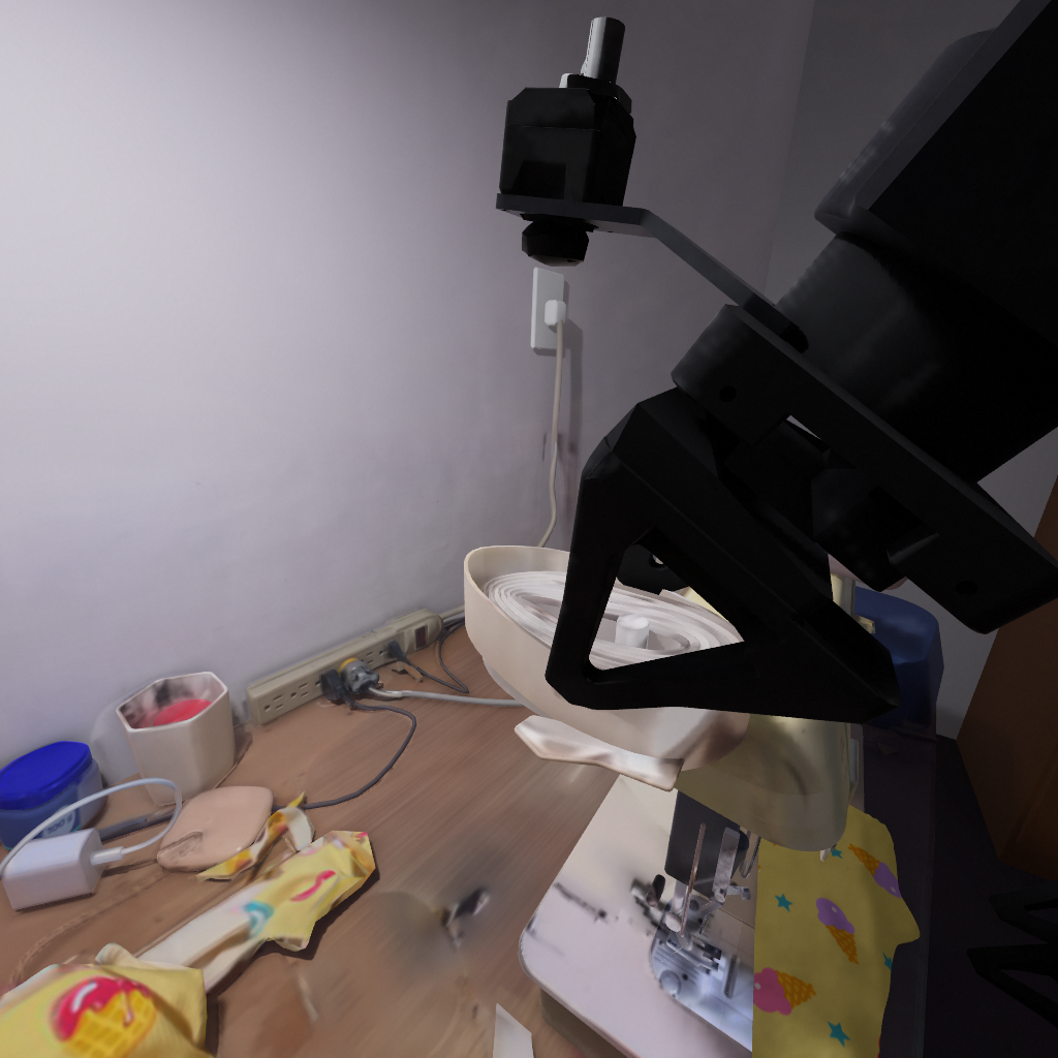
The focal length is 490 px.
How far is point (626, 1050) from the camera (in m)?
0.254
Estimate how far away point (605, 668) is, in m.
0.136
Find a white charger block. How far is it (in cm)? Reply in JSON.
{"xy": [68, 872], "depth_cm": 36.1}
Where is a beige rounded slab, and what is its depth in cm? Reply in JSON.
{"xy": [207, 815], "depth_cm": 43.0}
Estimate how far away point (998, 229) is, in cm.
6.6
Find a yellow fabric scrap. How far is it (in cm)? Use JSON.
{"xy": [323, 878], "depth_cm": 35.5}
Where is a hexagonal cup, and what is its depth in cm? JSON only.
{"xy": [205, 748], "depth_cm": 44.6}
